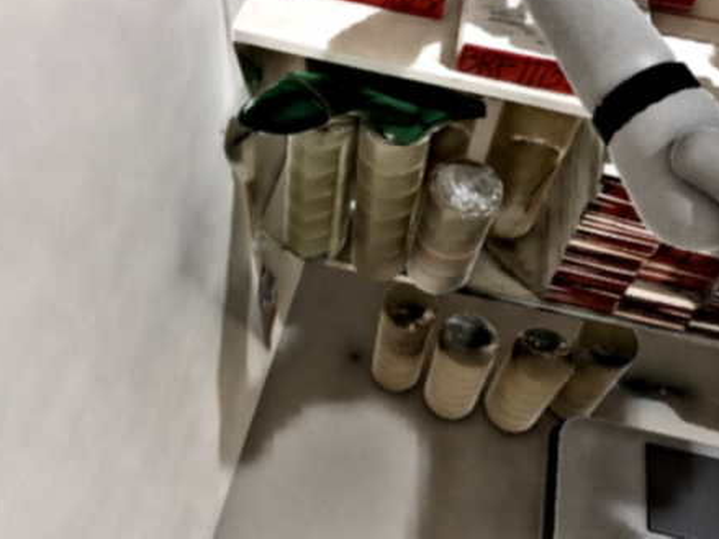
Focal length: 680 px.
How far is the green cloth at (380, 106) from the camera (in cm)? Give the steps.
True size ~ 27.5 cm
Edge pixels: (255, 97), (486, 114)
Size in pixels = sqrt((486 - 255)**2 + (114 - 97)**2) = 232 px
Distance from the camera = focal length * true size / size in pixels = 680 * 27.5 / 232 = 80.6 cm
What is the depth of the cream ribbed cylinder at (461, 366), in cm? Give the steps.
True size ~ 10.5 cm
Edge pixels: (432, 359), (487, 373)
Size in pixels = sqrt((487 - 432)**2 + (373 - 359)**2) = 57 px
Distance from the camera = focal length * true size / size in pixels = 680 * 10.5 / 57 = 125.3 cm
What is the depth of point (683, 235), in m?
0.374
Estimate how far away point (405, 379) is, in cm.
139.3
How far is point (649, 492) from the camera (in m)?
1.151
